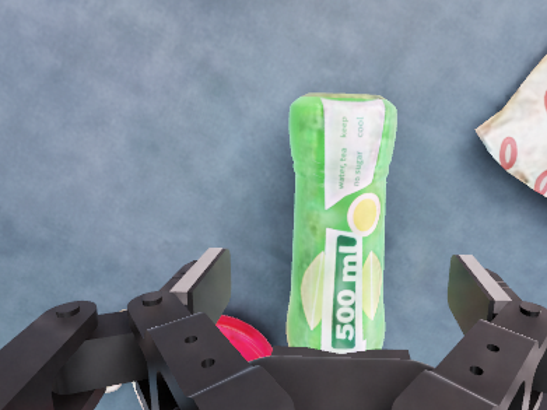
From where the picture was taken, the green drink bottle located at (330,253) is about 208 mm away.
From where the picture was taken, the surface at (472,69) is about 221 mm away.
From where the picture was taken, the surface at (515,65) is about 215 mm away.
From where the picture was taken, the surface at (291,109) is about 205 mm away.
